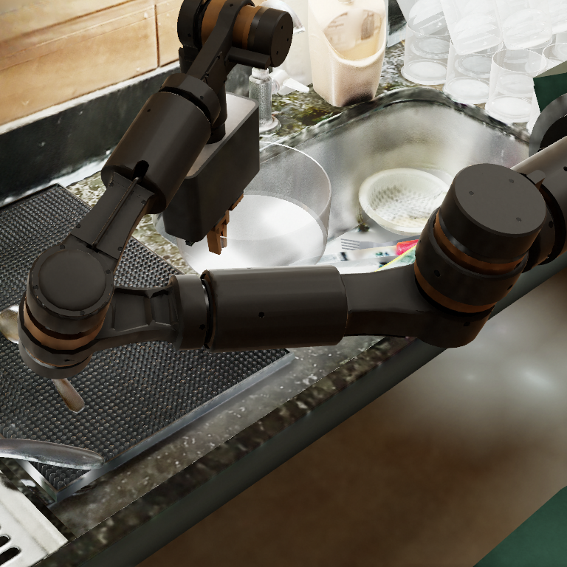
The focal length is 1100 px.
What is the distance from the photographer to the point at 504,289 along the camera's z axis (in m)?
0.954

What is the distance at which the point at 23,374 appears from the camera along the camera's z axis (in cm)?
117.2

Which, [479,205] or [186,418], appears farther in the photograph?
[186,418]

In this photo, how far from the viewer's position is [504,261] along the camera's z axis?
925 millimetres

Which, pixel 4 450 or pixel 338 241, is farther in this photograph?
pixel 338 241

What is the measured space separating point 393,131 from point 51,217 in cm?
61.4

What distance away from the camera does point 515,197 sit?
3.044 ft

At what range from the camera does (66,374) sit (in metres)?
0.953

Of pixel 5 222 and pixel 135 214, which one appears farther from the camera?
pixel 5 222

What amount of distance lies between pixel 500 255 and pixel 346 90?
78.5cm

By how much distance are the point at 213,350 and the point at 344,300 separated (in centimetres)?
12.1

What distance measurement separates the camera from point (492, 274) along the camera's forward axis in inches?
37.02

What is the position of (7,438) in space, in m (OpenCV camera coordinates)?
(-0.270, 0.152, 1.077)

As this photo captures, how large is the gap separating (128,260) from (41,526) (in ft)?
1.350

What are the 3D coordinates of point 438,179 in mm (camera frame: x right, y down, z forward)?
(249, -167, 1765)

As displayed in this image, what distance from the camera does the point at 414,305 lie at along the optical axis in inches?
38.90

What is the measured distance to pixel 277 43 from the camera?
38.83 inches
